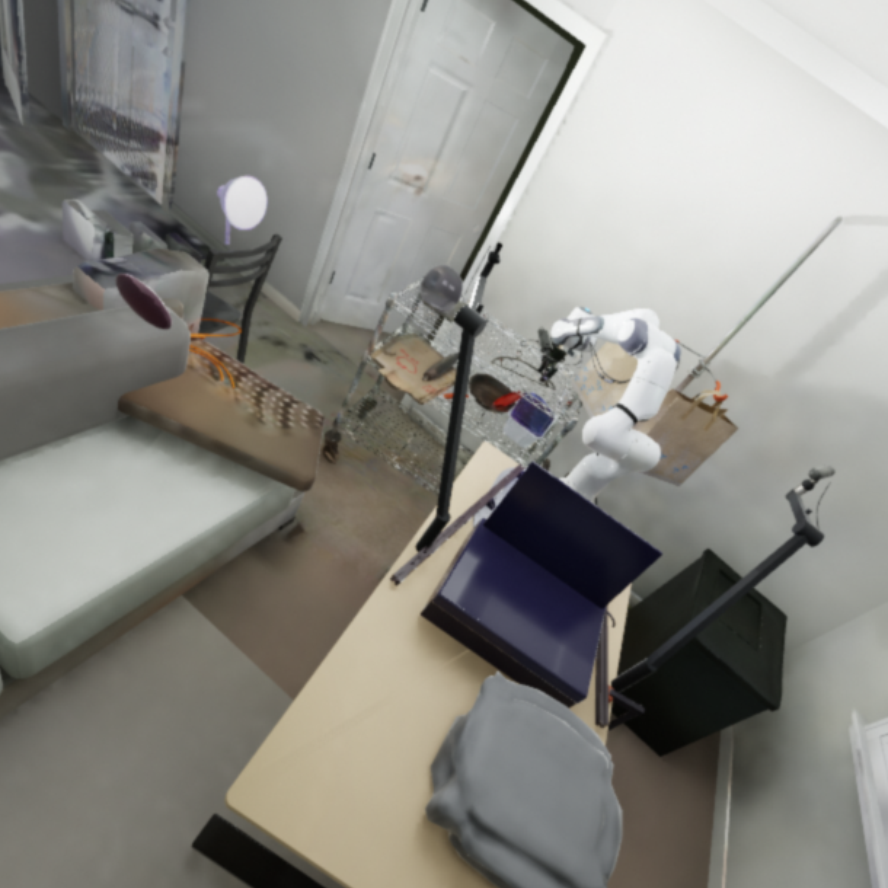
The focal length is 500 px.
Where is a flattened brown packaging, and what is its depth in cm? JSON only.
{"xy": [408, 355], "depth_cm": 227.8}
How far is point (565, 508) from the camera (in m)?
1.25
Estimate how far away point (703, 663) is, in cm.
200.6
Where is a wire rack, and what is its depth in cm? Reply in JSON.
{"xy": [331, 449], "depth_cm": 248.8}
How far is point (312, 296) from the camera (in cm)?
305.0
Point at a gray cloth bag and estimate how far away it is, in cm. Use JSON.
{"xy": [533, 811], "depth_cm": 94.0}
